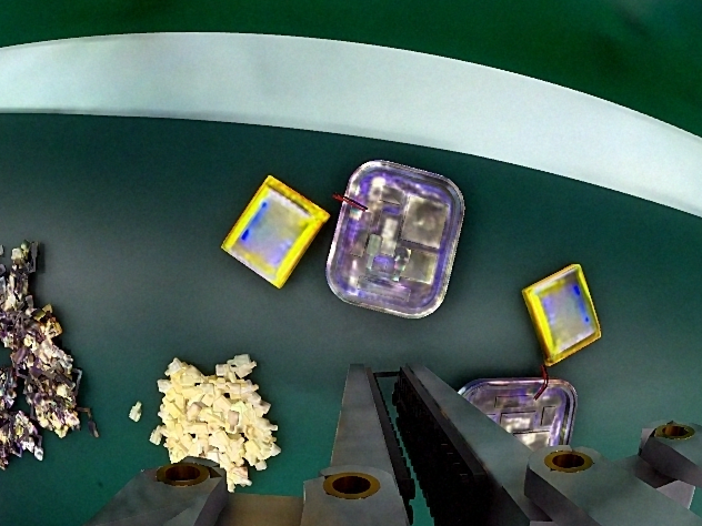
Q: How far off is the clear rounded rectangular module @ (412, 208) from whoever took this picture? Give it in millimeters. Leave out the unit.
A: 136
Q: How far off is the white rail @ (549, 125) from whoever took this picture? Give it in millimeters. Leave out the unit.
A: 145
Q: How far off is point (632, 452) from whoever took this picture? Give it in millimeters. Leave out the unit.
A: 141
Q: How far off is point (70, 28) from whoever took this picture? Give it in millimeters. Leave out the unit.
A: 166
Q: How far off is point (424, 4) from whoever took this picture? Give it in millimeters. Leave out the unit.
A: 166
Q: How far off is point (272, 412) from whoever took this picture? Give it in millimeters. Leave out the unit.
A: 142
